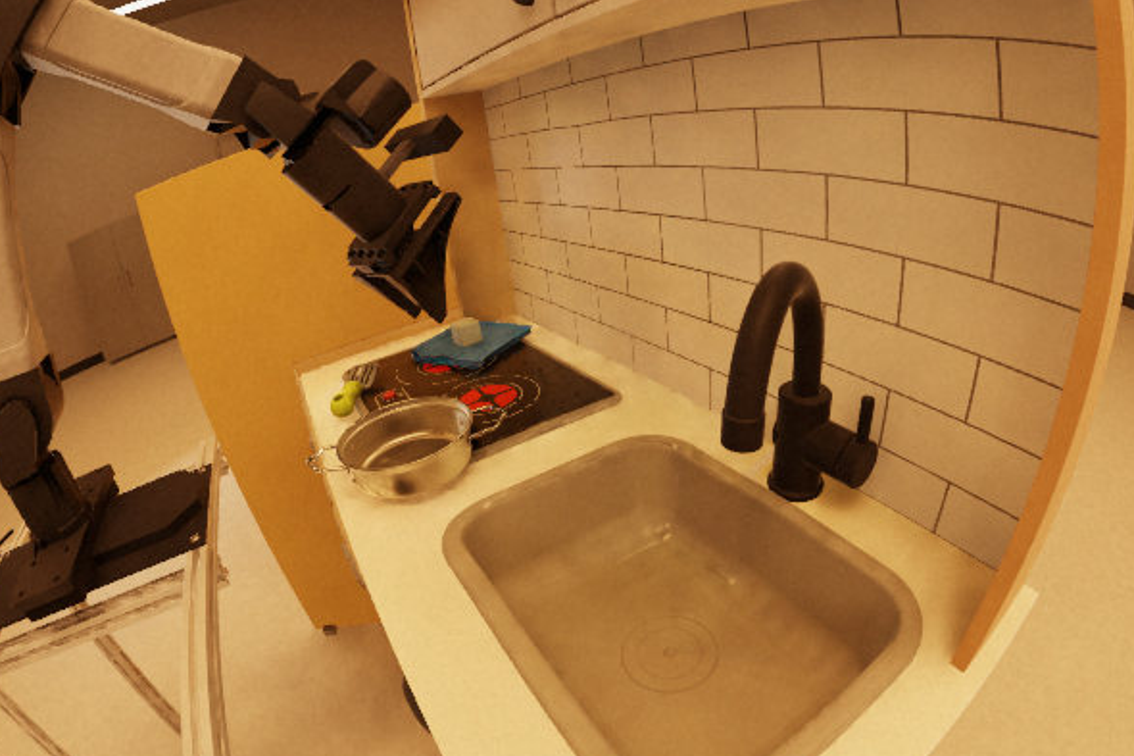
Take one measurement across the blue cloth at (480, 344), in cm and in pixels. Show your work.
Real span: about 12.5 cm
Edges: (413, 358), (526, 335)
Span in pixels = sqrt((526 - 413)^2 + (358 - 335)^2) = 115 px
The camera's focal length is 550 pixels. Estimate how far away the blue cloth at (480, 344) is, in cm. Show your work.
Depth = focal length * real span / span in pixels = 550 * 12.5 / 115 = 59.8 cm
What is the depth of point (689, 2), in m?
0.227
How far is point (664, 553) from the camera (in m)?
0.383
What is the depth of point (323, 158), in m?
0.384
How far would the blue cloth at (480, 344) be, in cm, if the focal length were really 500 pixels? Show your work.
Depth = focal length * real span / span in pixels = 500 * 12.5 / 115 = 54.3 cm
